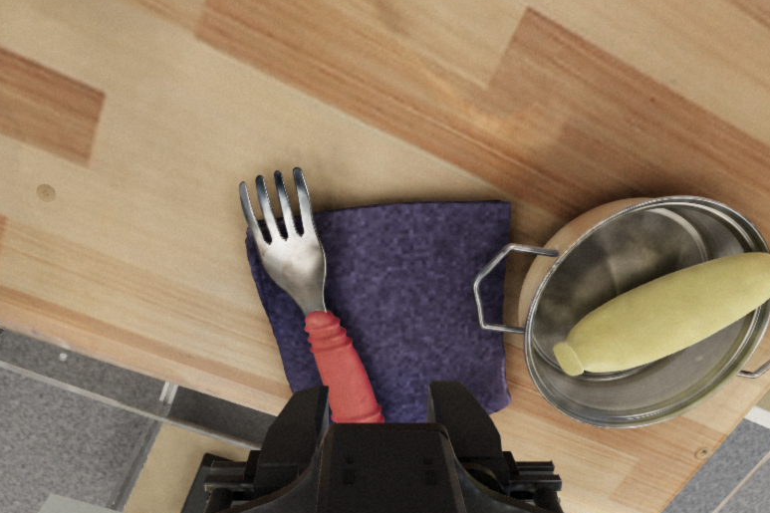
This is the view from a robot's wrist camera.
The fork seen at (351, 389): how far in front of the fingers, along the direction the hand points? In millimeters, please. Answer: About 39 millimeters along the axis.
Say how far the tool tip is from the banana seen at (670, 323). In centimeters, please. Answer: About 12.3 centimeters.
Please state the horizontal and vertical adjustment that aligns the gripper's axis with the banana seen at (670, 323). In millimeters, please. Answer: To center the banana seen at (670, 323) on the tool axis, the gripper moves 117 millimeters to the right and 21 millimeters up.
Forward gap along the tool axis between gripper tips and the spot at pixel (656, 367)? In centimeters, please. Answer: Something like 6.3 centimeters.
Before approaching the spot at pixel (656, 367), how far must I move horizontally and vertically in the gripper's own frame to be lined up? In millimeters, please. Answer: The in-plane displacement from the gripper axis to the spot at pixel (656, 367) amounts to 135 millimeters to the right and 15 millimeters down.
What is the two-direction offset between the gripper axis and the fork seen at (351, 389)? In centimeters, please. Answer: The gripper should go 1.0 centimeters to the left and 1.4 centimeters down.
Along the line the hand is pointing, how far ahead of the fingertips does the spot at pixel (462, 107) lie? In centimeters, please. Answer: The spot at pixel (462, 107) is 5.8 centimeters ahead.
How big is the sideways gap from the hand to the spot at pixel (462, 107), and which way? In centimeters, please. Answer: My estimate is 3.3 centimeters to the right.
